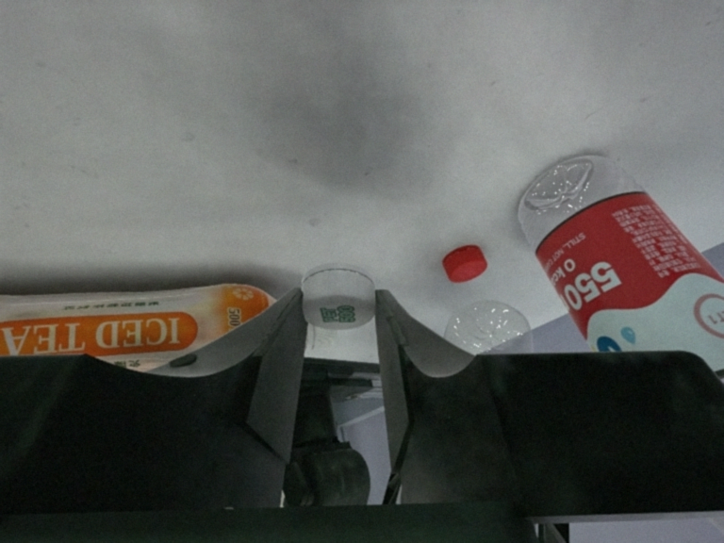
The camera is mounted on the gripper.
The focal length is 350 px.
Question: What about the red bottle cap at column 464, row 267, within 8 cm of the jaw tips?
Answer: Nope.

